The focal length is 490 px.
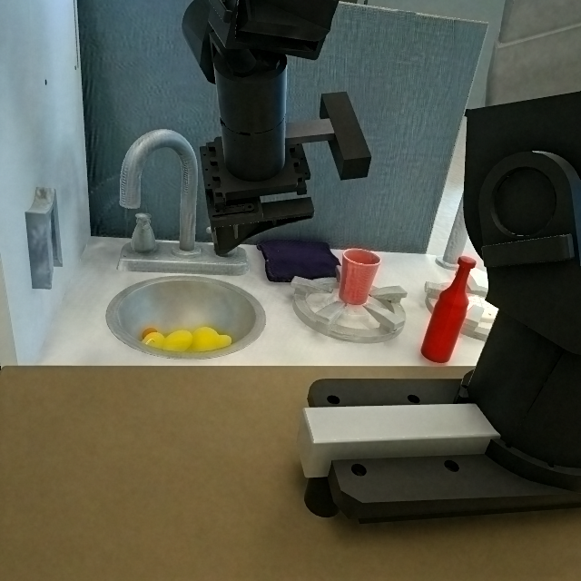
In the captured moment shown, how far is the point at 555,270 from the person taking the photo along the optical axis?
0.540 feet

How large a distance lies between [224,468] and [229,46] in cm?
27.8

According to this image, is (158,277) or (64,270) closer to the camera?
(64,270)

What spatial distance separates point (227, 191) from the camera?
1.456ft

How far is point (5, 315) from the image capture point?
1.146ft

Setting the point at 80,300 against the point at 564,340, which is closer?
the point at 564,340

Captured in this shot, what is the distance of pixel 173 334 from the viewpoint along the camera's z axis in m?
0.513

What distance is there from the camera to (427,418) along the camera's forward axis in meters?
0.207

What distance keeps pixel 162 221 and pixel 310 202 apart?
268mm

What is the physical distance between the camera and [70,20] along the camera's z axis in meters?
0.496

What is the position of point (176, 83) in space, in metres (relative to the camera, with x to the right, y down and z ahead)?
(-0.135, -0.245, 0.578)

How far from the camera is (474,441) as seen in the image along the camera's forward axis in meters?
0.203

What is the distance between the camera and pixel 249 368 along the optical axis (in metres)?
0.296

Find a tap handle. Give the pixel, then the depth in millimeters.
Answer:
(142, 229), 578 millimeters

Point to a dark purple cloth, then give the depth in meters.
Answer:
(317, 260), 0.657 meters

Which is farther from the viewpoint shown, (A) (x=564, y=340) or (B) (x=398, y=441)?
(B) (x=398, y=441)

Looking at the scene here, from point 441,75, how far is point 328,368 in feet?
1.599

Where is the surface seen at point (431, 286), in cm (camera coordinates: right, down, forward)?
(17.3, -0.5, 60.0)

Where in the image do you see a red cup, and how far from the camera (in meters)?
(356, 273), 0.528 meters

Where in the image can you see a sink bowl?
(243,316)

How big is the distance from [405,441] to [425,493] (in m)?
0.020

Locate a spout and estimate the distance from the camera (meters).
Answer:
(188,221), 0.579 meters
